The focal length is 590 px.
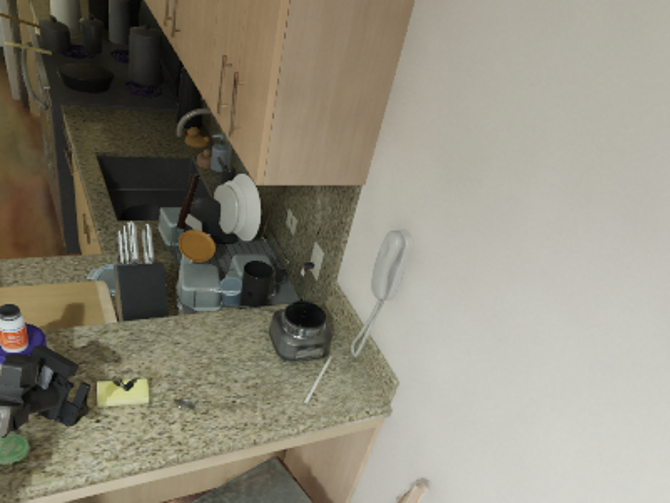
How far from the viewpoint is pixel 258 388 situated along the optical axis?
5.429ft

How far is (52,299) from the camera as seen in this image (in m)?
1.92

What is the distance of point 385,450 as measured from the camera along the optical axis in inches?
68.59

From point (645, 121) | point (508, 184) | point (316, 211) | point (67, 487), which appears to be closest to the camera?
point (645, 121)

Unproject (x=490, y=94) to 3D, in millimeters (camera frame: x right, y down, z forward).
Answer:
(328, -320, 1253)

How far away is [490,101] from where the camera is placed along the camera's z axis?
1.25 meters

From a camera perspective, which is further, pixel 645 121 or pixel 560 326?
pixel 560 326

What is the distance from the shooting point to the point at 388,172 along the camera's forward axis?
1634mm

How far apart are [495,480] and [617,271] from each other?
59.7cm

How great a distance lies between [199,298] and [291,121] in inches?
29.02

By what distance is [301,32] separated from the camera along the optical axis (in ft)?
4.68

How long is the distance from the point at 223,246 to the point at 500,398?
138.6 cm

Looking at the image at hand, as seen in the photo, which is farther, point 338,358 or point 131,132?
point 131,132

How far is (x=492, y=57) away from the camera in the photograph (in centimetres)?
124.5

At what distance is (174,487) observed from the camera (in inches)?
90.72

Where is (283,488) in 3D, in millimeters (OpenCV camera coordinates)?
(-158, 736, 1777)

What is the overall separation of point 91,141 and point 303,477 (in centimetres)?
167.9
